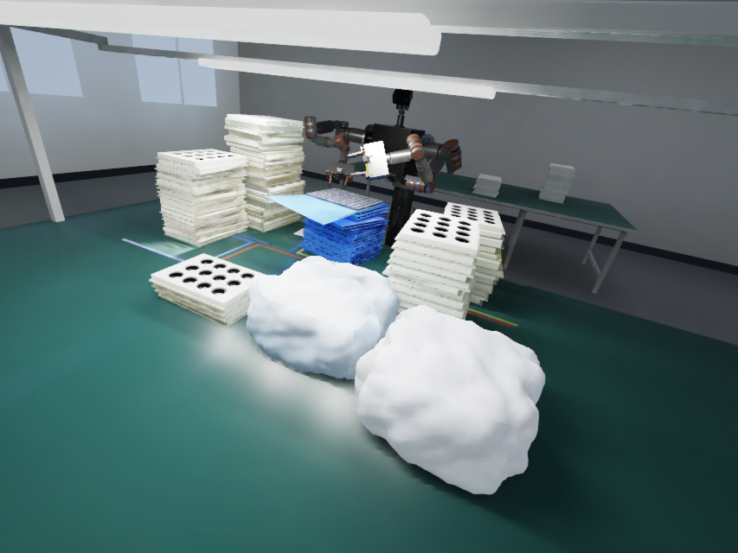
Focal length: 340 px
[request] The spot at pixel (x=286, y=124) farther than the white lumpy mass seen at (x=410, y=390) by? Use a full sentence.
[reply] The extra depth of the spot at pixel (x=286, y=124) over the white lumpy mass seen at (x=410, y=390) is 1036 millimetres.
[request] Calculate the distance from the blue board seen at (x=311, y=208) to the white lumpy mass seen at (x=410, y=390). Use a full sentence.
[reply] The straight-line distance between the blue board seen at (x=311, y=208) and the white lumpy mass seen at (x=410, y=390) is 981 millimetres.
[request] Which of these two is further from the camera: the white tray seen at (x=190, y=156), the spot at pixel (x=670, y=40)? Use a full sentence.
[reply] Given the white tray seen at (x=190, y=156) and the spot at pixel (x=670, y=40), the farther one from the lens is the white tray seen at (x=190, y=156).
